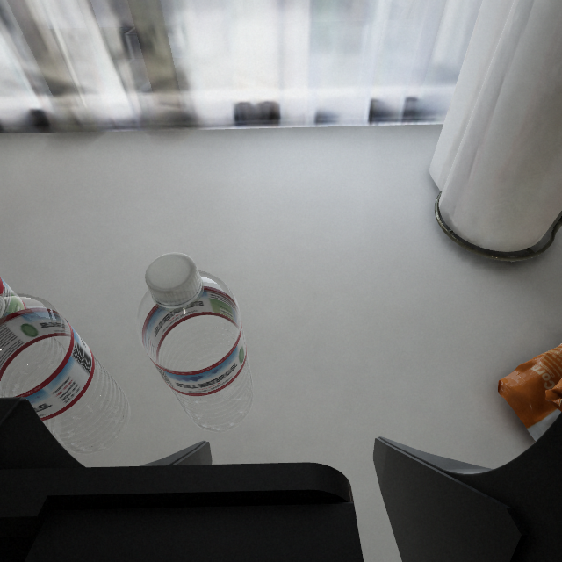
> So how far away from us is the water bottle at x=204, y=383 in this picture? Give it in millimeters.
265 millimeters or so.
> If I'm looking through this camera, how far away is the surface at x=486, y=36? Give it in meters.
0.394 meters, roughly.
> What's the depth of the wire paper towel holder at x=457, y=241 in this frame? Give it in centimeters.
Its depth is about 47.1 centimeters.
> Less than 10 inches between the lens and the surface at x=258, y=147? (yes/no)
No.
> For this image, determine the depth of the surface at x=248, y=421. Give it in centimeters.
About 36.9 centimeters.
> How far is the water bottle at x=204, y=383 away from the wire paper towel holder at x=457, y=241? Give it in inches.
13.5 inches or so.
